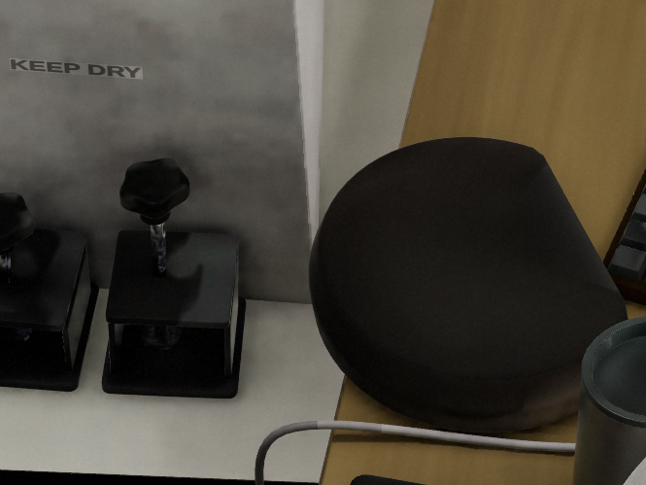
Prompt: Is the black desk clamp seen at x=157, y=294 nearer than 10 feet to the camera or not?
Response: yes

Prompt: How far does the camera sit from the surface at x=114, y=161?
Response: 5.0 feet

Prompt: what is distance of the surface at x=258, y=191 to the camera
Response: 5.0 feet

Prompt: Checking: how far is the surface at x=258, y=191 from the black desk clamp seen at x=157, y=294?
Response: 0.3 feet

Prompt: What is the true 3D distance from the surface at x=510, y=353 to the surface at x=86, y=78?
Response: 1.1 feet

Prompt: What's the camera depth reading for the surface at x=357, y=385?
Response: 4.6 feet

